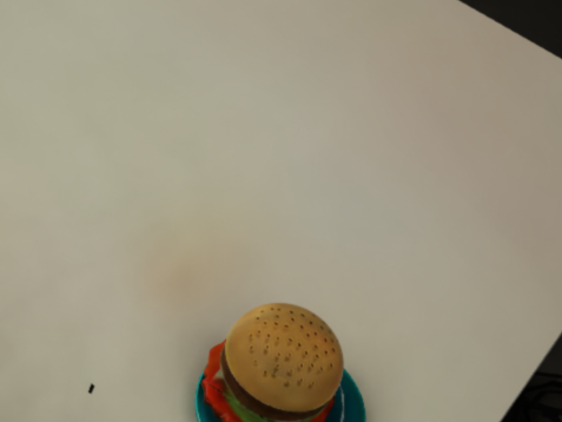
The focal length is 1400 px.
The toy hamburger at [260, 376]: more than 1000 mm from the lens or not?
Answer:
No
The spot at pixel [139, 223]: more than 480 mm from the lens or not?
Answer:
Yes
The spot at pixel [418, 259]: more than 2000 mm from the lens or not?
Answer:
No
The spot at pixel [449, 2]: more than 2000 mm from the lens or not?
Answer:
No
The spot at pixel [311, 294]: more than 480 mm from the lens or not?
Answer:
Yes
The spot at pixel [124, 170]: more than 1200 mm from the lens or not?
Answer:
No
